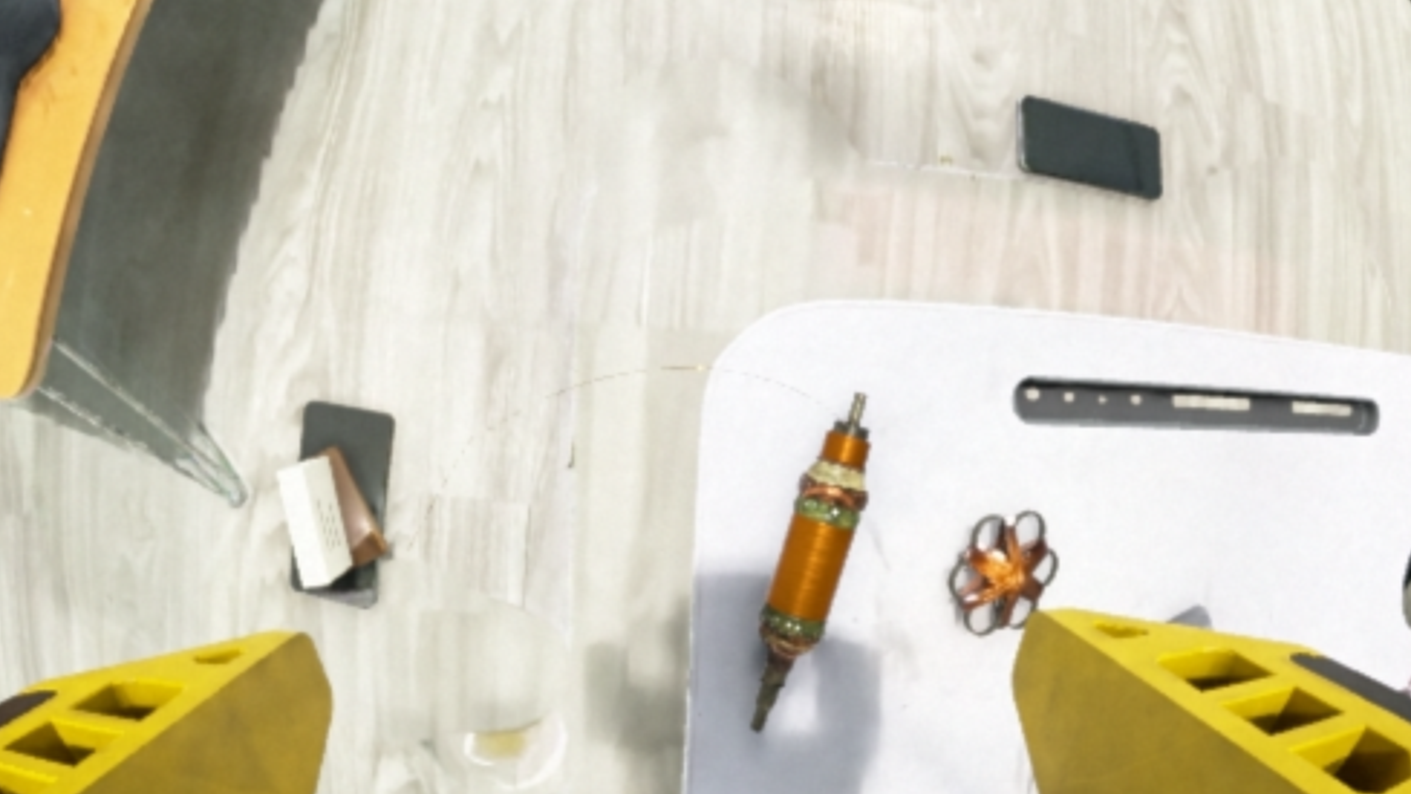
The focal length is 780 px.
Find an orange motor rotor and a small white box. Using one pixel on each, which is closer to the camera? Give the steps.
Orange motor rotor: at (823, 535), depth ≈ 32.4 cm
Small white box: at (301, 492), depth ≈ 52.7 cm
Compare the depths: 32.4 < 52.7
Answer: orange motor rotor
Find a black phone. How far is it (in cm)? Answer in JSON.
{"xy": [1043, 142], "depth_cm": 56.9}
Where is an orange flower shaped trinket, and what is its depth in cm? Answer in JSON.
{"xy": [1005, 558], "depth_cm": 33.6}
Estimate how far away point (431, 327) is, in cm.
59.3
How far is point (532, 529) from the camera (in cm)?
60.5
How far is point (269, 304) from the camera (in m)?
0.591
